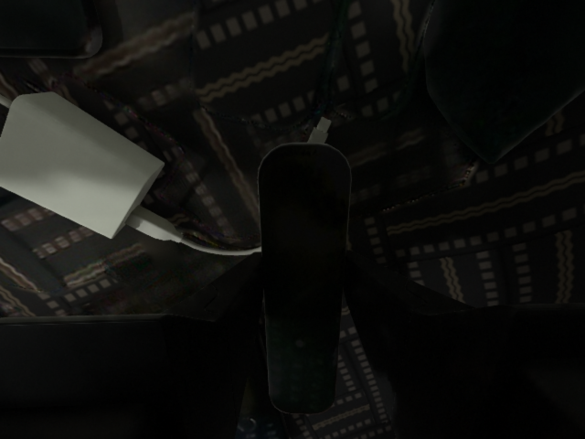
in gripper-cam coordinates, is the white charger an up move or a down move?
Up.
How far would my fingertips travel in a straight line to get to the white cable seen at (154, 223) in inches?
3.5 inches.
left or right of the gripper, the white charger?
Left.
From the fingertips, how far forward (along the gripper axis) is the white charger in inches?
0.9 inches.
